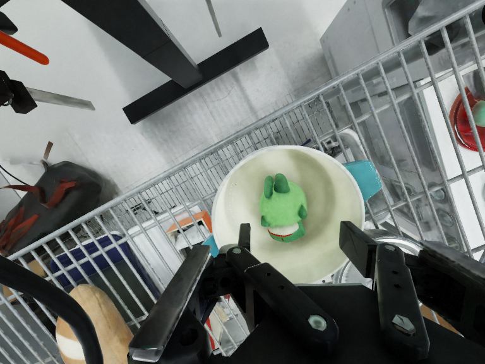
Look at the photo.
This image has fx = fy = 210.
Find the gripper displacement, left-right and up-down in the camera view, that aligns it with point (11,90). In meters, please. Roughly is fine.

left by 0.32 m, up by 0.12 m

does the gripper's pointing line pass within 0.01 m of point (265,187)

nope

How far left or right, up or down, and forward or back must the fingertips move to reach point (457,71) (meters)? Roughly is fine.

right by 0.16 m, up by 0.13 m, forward by 0.07 m

Work out whether, in its camera frame, the gripper shifts up or down to point straight at the green plush toy seen at (287,200).

up

What's the camera's distance to the green plush toy seen at (287,200) (meters)? Roughly is fine.

0.19 m

Point (265,187): how far in front of the fingers, along the direction the hand points (meters)? Roughly is fine.

0.04 m

Tell me how much farther the gripper must advance to line up with point (11,90). In meters, please. Roughly is fine.

0.10 m

